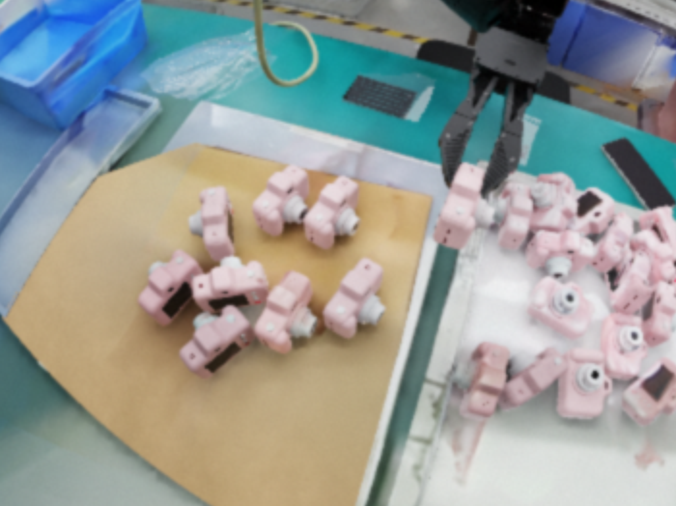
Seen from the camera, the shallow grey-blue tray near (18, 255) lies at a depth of 54.6 centimetres.
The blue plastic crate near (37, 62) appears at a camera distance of 74.6 centimetres.
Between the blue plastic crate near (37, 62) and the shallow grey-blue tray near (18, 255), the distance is 49.0 centimetres.
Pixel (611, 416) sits 43.6 centimetres from the camera.
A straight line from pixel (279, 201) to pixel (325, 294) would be 12.0 centimetres long.
